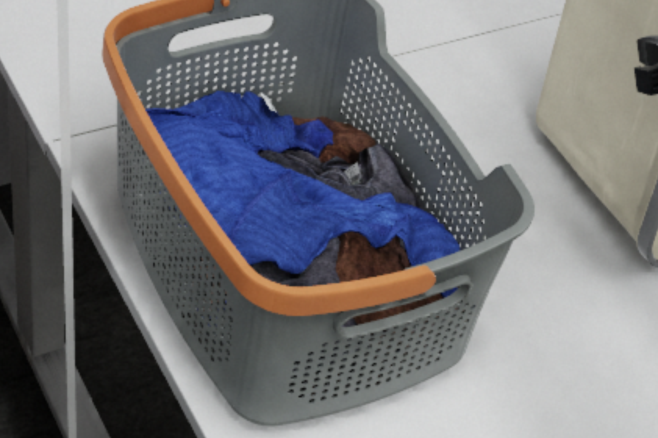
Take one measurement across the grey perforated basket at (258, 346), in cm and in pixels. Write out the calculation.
True size ≈ 29.9 cm
Opposite edges: (142, 262), (440, 112)
Apparent size = √((440 - 142)² + (262 - 112)²) = 334 px
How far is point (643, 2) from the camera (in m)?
1.140
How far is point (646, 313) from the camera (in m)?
1.202
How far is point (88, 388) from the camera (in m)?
1.966
